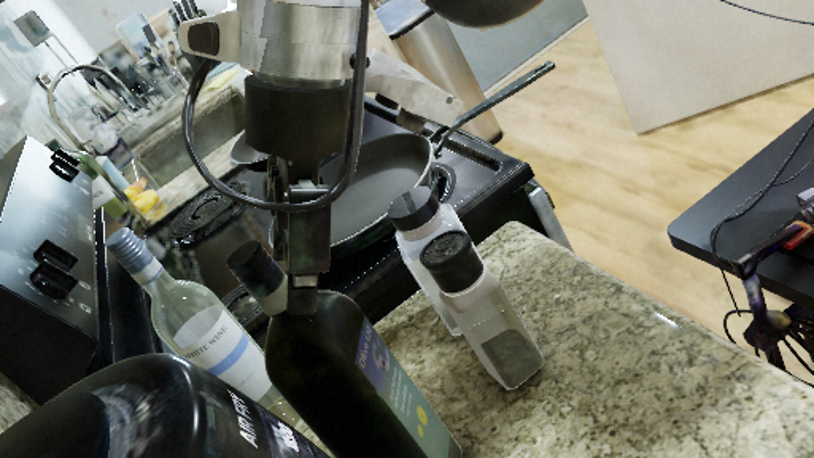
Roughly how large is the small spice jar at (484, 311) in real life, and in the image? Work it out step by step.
Actual size: about 17.6 cm
Edge pixels: (436, 237), (527, 379)
Apparent size = sqrt((527 - 436)^2 + (379 - 237)^2) = 169 px
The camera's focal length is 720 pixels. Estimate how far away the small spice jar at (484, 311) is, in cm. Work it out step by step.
Distance from the camera = focal length * actual size / apparent size = 720 * 17.6 / 169 = 75.0 cm
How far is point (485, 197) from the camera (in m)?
0.96
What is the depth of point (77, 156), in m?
1.62
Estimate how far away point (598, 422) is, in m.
0.65
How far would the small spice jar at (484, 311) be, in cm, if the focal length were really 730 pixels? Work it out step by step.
Distance from the camera = focal length * actual size / apparent size = 730 * 17.6 / 169 = 76.0 cm
